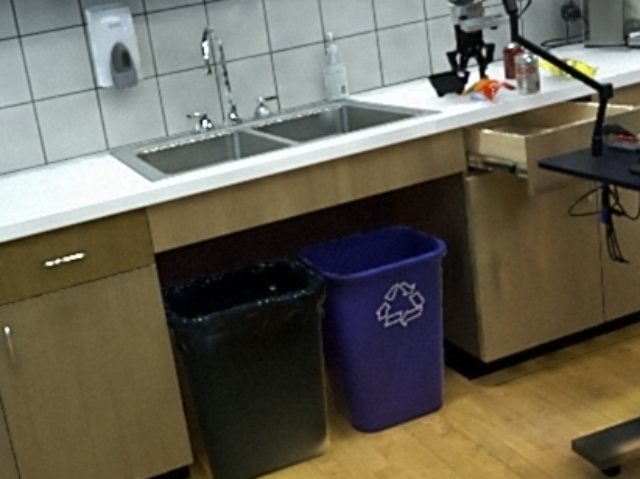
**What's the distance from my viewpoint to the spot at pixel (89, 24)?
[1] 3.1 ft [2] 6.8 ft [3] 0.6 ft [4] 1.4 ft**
[2]

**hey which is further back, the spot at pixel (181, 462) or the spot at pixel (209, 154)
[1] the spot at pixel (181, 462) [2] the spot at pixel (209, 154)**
[2]

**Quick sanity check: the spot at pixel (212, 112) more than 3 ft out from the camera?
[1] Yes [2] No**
[1]

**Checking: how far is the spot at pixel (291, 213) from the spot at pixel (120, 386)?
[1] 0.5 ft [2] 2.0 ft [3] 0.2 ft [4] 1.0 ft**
[2]

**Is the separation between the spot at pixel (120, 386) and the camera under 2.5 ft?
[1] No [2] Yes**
[1]

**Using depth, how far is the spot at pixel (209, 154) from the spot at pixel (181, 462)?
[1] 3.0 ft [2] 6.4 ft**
[1]

